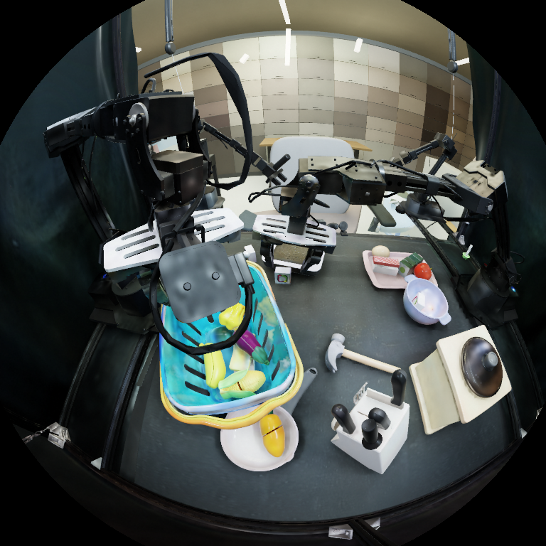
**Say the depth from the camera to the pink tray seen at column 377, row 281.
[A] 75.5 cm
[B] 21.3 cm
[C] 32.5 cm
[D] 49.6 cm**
D

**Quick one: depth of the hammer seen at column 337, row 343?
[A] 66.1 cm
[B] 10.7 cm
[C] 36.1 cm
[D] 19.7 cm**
C

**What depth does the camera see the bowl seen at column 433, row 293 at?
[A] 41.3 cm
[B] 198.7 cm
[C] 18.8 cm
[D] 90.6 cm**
A

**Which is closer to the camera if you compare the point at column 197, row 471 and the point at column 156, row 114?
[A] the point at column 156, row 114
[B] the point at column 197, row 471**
A

